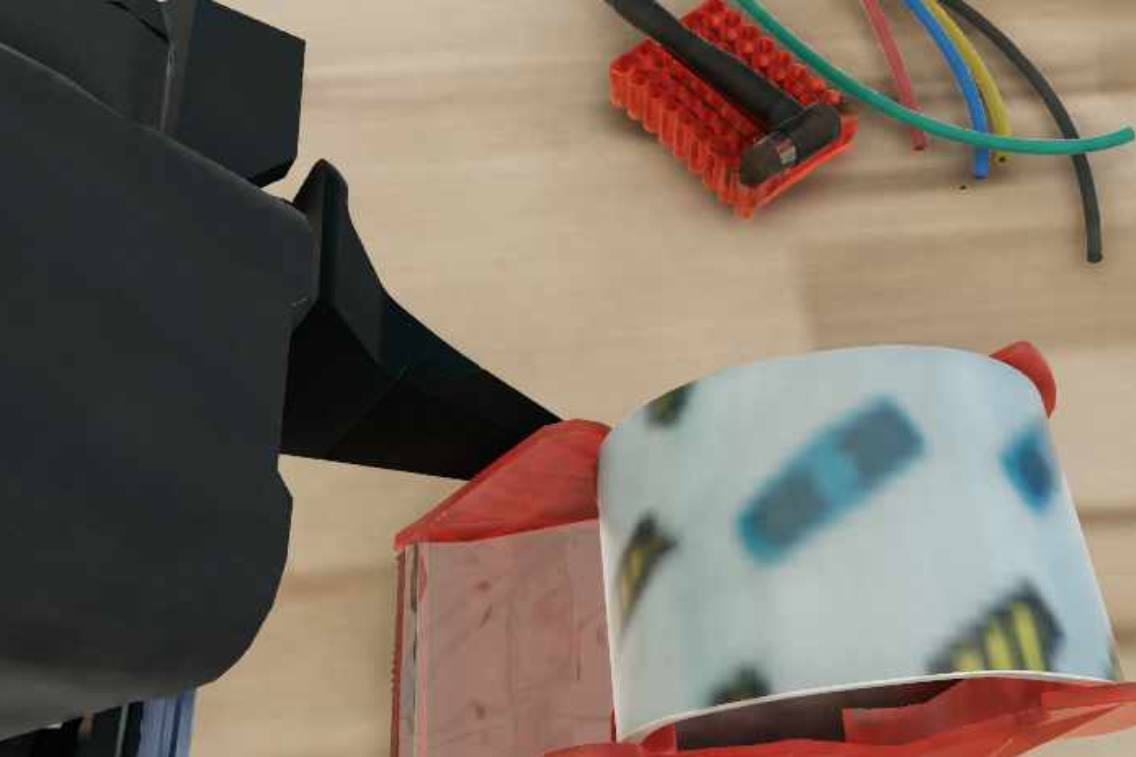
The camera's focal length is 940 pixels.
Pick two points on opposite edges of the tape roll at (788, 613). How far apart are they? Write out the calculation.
Physical size ~ 13.0 cm
Opposite edges: (397, 599), (1089, 555)
Size in pixels = sqrt((1089 - 397)**2 + (599 - 555)**2) = 693 px
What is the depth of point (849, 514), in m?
0.13
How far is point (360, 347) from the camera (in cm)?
15.1
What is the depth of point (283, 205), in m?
0.09
